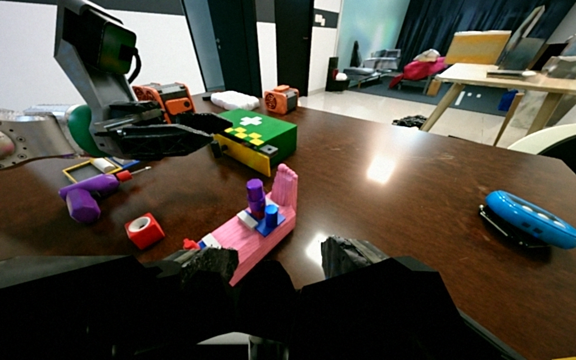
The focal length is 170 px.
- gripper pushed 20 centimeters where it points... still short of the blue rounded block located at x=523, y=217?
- no
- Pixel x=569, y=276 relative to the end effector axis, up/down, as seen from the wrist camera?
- down: 5.9 centimeters
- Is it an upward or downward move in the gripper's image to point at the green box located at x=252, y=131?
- up
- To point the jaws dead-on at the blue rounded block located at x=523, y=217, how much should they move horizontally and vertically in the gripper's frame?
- right: 26.7 centimeters and up: 0.0 centimeters
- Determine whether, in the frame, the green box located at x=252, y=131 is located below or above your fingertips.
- above
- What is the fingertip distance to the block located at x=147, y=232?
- ~18.6 centimeters
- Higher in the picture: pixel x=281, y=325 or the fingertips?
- the fingertips
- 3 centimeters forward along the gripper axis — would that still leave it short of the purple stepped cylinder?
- yes
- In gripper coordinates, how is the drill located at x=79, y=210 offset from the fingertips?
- left: 25.2 centimeters, up: 0.5 centimeters and forward: 12.3 centimeters
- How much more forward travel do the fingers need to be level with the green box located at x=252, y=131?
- ~22.7 centimeters
